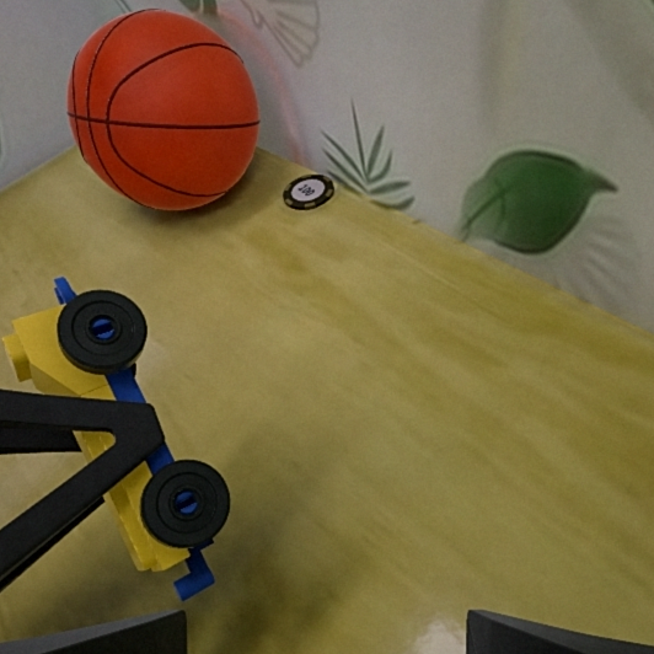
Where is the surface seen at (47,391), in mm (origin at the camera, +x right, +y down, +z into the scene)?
(-99, 23, 222)

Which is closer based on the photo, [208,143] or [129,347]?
[129,347]

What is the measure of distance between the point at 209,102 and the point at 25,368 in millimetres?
254

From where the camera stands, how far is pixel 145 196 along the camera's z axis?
43.9 centimetres

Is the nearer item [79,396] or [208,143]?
[79,396]

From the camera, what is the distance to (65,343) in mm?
197

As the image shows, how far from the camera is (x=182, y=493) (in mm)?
194

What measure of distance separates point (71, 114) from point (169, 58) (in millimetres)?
78

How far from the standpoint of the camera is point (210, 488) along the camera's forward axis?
19.7 centimetres

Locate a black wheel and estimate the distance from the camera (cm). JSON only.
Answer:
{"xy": [126, 353], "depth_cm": 20.3}

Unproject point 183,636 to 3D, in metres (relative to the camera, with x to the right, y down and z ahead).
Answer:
(-0.023, 0.049, 0.096)

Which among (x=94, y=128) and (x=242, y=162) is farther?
(x=242, y=162)

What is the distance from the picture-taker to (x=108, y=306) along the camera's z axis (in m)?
0.207

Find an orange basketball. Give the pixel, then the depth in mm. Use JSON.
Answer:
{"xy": [154, 95], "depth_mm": 396}

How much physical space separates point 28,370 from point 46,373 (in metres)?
0.018

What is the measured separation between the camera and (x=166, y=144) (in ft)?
1.334

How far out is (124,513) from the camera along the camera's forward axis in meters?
0.197

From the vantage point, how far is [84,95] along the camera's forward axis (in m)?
0.408

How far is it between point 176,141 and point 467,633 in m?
0.372
